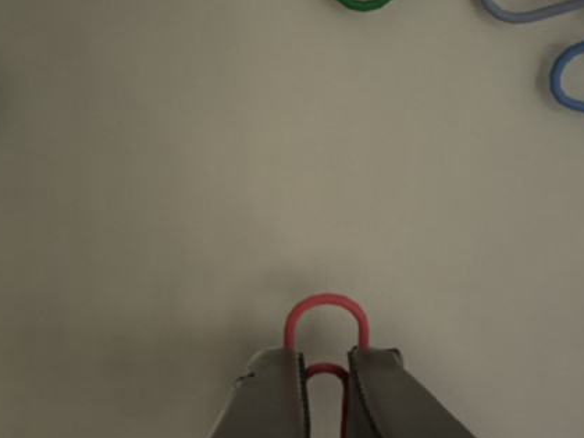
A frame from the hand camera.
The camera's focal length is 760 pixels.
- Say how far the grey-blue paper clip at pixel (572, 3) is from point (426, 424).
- 1.6 inches
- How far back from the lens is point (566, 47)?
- 2.9 inches
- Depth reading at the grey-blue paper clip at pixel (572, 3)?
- 2.7 inches
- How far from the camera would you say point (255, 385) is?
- 2.6 inches
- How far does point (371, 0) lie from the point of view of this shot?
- 2.7 inches
